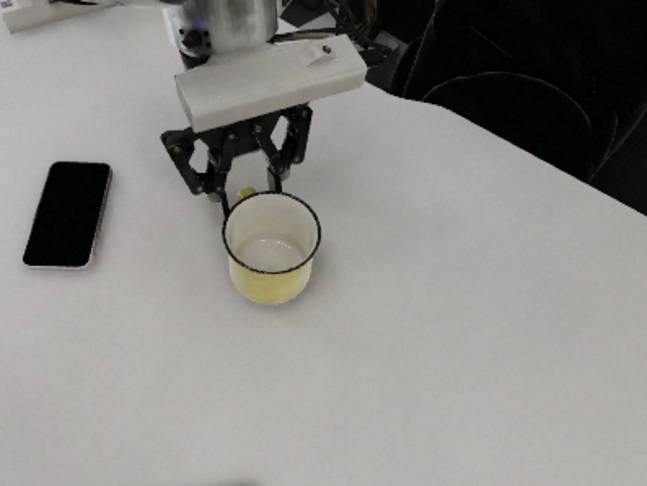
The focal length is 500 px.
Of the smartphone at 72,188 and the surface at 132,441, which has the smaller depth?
the surface at 132,441
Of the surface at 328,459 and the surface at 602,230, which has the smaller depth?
the surface at 328,459
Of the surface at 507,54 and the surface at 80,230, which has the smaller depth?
the surface at 80,230
